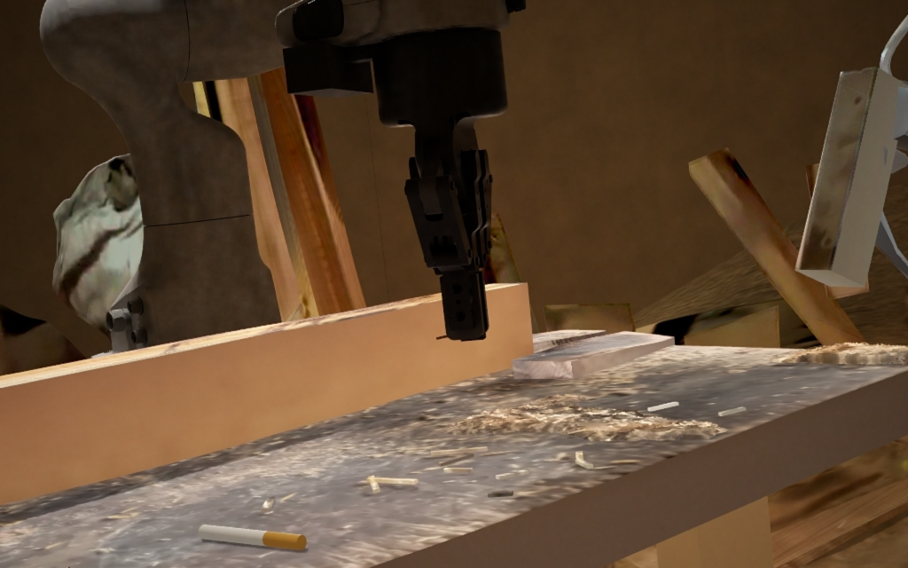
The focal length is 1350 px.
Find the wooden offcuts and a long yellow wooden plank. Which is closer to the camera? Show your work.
Wooden offcuts: pixel (730, 194), depth: about 218.0 cm
Long yellow wooden plank: pixel (230, 398), depth: about 95.9 cm
Comparison: 95.9 < 218.0
Closer to the camera: long yellow wooden plank
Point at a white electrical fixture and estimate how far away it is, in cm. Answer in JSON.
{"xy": [871, 141], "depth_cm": 84.8}
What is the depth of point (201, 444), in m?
0.941
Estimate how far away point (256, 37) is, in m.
1.328
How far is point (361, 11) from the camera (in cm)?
74.8
